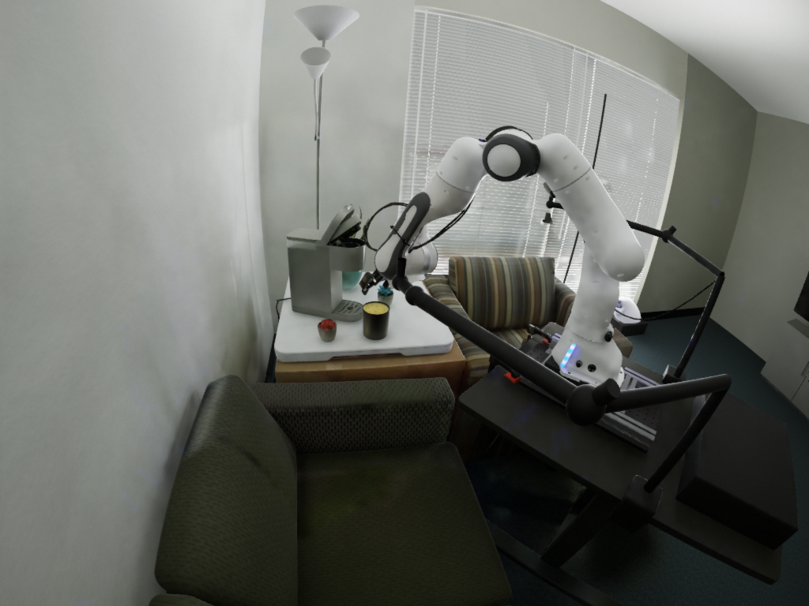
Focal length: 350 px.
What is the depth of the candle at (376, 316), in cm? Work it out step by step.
Physical size: about 12.9 cm
Opposite edges: (376, 301), (376, 340)
Size in the image = 340 - 301 = 39 px
Distance from the camera = focal length * physical size / size in the image = 350 * 12.9 / 39 = 115.8 cm
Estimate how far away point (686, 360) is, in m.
0.838
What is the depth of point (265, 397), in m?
0.917
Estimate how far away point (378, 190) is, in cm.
182.0
